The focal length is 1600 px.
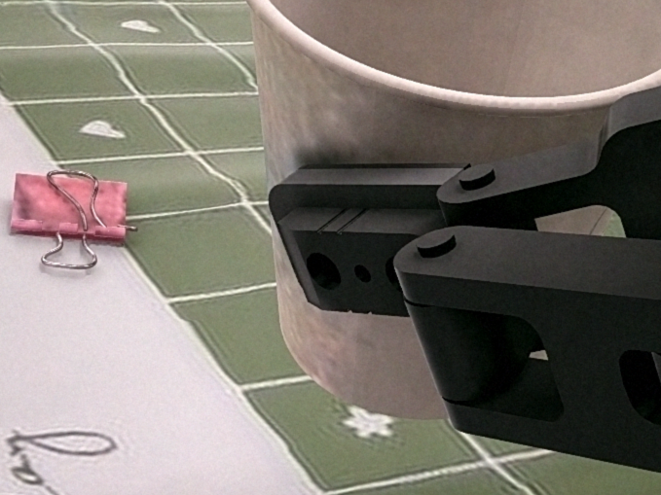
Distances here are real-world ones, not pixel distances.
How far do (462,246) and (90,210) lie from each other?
29.8cm

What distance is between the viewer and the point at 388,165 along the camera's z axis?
0.237 metres

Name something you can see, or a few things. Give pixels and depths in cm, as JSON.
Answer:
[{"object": "pink binder clip", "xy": [89, 203], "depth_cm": 48.5}]

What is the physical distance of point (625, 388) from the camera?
0.181 m

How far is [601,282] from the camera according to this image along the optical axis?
178 mm

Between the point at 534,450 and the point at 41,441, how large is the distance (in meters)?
0.125

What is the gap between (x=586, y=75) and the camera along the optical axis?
286mm

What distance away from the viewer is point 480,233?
7.91 inches

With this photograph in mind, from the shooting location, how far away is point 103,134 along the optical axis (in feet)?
1.818

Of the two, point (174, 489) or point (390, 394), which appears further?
point (174, 489)

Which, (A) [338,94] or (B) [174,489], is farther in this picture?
(B) [174,489]

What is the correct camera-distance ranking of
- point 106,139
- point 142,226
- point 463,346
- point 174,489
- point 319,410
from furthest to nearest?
point 106,139
point 142,226
point 319,410
point 174,489
point 463,346

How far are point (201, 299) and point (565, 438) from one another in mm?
276

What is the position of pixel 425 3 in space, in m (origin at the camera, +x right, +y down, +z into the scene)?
(0.018, -0.045, 0.294)

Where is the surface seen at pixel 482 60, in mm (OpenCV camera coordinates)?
(28, -35, 300)

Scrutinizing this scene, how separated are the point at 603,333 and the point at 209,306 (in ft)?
0.939

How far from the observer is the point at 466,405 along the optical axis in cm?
20.4

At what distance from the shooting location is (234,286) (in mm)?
470
